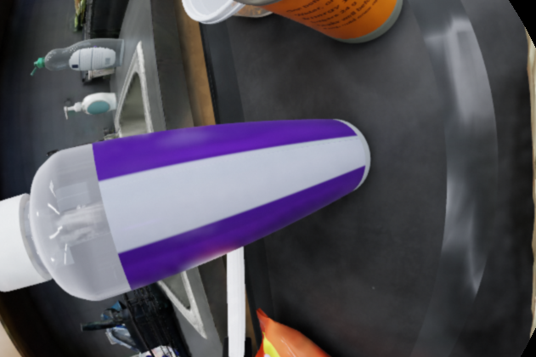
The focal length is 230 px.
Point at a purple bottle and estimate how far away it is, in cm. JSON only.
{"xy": [267, 168], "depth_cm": 6.9}
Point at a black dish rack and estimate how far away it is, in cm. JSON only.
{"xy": [156, 316], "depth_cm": 51.4}
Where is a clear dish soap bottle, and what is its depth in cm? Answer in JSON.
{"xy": [100, 54], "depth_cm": 41.2}
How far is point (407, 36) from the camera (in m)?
0.076
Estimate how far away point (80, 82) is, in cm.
68.0
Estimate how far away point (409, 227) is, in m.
0.102
